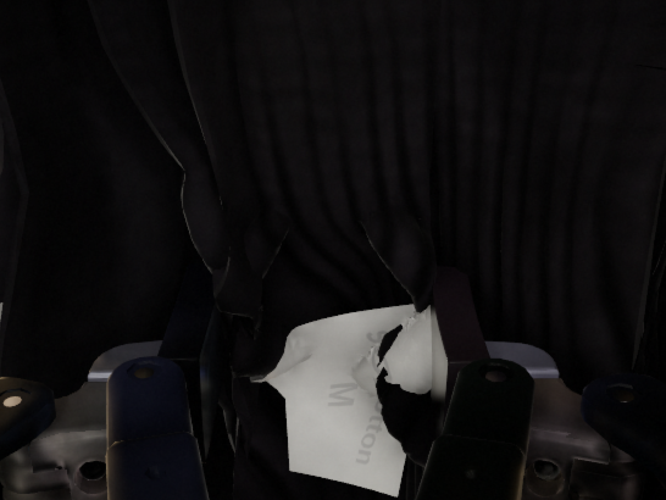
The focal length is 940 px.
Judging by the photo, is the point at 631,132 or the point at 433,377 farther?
the point at 433,377

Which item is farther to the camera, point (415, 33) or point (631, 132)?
point (415, 33)

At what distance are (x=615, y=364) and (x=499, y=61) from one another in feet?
0.19

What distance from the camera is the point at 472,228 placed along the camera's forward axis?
17.8cm

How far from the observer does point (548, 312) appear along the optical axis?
171mm

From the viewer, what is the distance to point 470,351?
0.16 m

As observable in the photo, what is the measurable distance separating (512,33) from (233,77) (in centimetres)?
5.0

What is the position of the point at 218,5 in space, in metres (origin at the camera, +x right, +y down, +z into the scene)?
(-0.020, -0.042, 0.161)

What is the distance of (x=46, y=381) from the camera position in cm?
17.8

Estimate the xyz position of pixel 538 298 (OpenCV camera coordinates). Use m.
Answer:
(0.037, 0.009, 0.170)

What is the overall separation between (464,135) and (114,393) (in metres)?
0.08

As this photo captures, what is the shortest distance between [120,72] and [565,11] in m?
0.08

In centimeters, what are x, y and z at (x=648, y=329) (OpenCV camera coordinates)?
(6.5, 1.6, 19.3)

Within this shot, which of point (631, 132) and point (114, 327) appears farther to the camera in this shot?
point (114, 327)

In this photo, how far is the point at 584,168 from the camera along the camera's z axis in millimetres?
153

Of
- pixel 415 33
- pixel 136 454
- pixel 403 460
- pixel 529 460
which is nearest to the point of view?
pixel 136 454

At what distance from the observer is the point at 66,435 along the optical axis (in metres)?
0.14

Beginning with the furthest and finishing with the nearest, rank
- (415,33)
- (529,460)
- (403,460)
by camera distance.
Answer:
1. (403,460)
2. (415,33)
3. (529,460)

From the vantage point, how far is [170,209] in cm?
18.8

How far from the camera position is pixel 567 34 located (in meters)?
0.15

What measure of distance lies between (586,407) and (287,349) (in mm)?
70

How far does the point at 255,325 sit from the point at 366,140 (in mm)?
41

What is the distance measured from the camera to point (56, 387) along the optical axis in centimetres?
18.0
